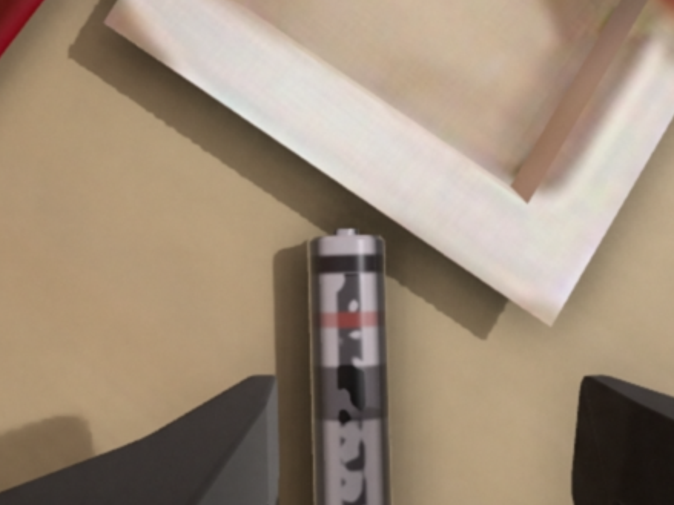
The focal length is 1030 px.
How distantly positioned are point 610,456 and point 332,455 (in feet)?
0.15

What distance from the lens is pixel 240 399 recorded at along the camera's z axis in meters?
0.09

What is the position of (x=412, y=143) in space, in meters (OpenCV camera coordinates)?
(0.010, -0.014, 0.135)

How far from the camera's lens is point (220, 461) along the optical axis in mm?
66

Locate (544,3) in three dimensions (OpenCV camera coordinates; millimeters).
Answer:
(29, -35, 145)

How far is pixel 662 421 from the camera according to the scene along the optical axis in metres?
0.08

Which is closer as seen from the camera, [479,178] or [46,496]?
[46,496]

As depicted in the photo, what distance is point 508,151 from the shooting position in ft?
0.47

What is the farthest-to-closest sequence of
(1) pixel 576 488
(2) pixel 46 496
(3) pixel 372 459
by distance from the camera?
(3) pixel 372 459 > (1) pixel 576 488 > (2) pixel 46 496

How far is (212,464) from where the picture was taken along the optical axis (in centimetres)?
6.5

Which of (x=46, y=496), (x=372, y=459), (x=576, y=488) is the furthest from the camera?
(x=372, y=459)

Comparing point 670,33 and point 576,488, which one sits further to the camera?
point 670,33

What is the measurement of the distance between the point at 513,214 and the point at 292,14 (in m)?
0.04

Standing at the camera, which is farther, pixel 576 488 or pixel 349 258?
pixel 349 258

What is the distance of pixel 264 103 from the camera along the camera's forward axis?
0.443 ft

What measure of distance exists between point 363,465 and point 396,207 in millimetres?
34

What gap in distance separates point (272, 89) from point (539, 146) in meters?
0.04

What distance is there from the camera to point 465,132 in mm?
144

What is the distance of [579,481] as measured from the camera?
0.11 metres

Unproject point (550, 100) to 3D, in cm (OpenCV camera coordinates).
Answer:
(3.0, -2.1, 14.5)

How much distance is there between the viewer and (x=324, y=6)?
0.14 meters

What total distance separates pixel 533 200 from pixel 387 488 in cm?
4.2

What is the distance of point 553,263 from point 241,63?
4.9 centimetres
